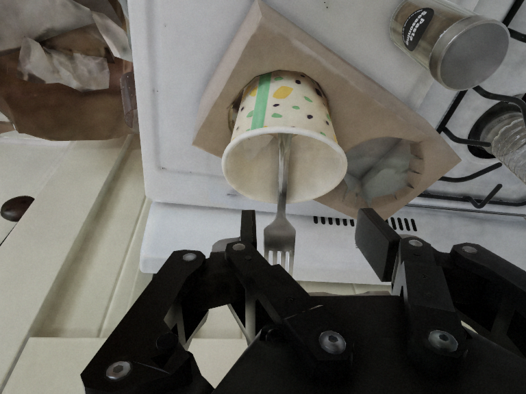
Q1. For the fingertips to meet the silver fork, what sideways, vertical and forward/back shift is required? (Unit: centimetres)
A1. left 0.6; down 4.8; forward 7.8

Q2. Looking at this wrist-camera photo, should the end effector go up or down to be pointed right at the spice jar seen at x=417, y=40?
A2. up

Q3. Left of the end effector or right of it, where's the spice jar seen at x=417, y=40?
A3. right

Q4. nearest to the jaws — the stove grate seen at x=465, y=199 or the surface at x=255, y=51?
A4. surface at x=255, y=51

Q5. Euclidean distance, fingertips → the surface at x=346, y=143? (Unit: centimetres) Leave out the unit.
A5. 11.9

Q6. What lateral offset separates the surface at x=419, y=232 from the gripper's fingertips? (Unit: centimetres)
A6. right 22.1

Q7. How far off is the spice jar seen at x=417, y=40 from whoever took this picture? (Unit: centimetres) Leave out the unit.
A7. 22.7

